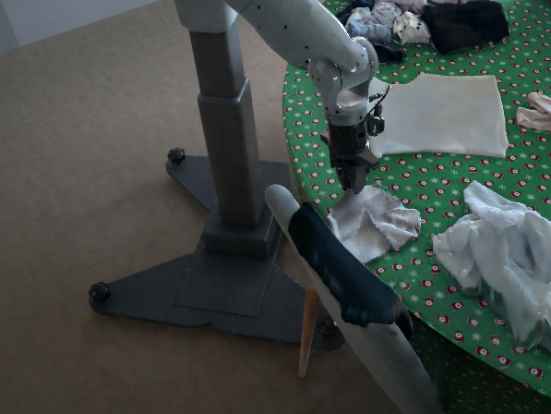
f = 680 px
Operator: Please tell me whether the chair at [407, 389] or the folded black garment at [473, 30] is farther from the camera.
A. the folded black garment
B. the chair
Robot: A. the folded black garment
Operator: In this picture, how far from the camera is the crumpled white shirt at [504, 233]?
A. 30 inches
B. 44 inches
C. 21 inches
D. 64 inches
Robot: B. 44 inches
Operator: I need to know if the dark garment at [316, 243] is closer than 60 inches to the camera.
A. No
B. Yes
Robot: B. Yes
